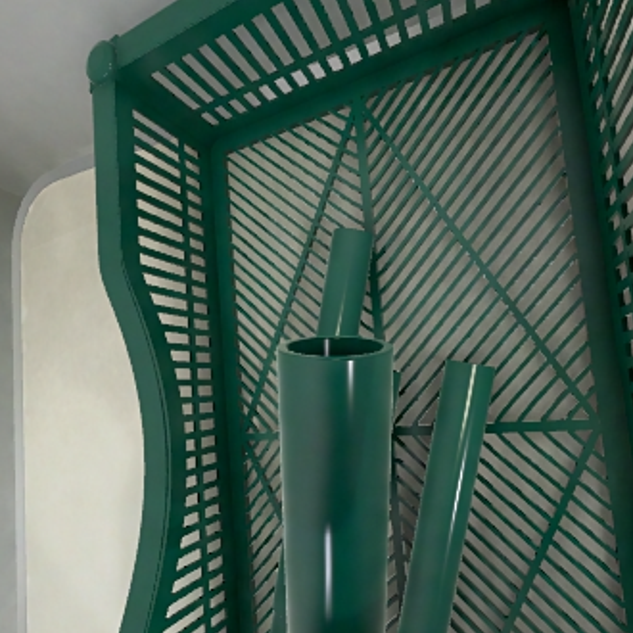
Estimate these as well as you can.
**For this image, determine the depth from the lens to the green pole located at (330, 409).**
Approx. 6.1 cm.

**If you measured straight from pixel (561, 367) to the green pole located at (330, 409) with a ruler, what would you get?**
Approx. 13.9 cm.

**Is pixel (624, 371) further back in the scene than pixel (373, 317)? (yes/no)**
No.

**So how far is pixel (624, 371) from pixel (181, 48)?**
Approx. 23.9 cm.

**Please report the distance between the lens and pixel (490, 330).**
Approx. 17.2 cm.

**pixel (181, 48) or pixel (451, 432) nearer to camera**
Pixel (451, 432).

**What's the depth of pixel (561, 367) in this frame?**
Approx. 15.8 cm.

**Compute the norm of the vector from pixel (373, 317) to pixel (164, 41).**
Approx. 16.0 cm.

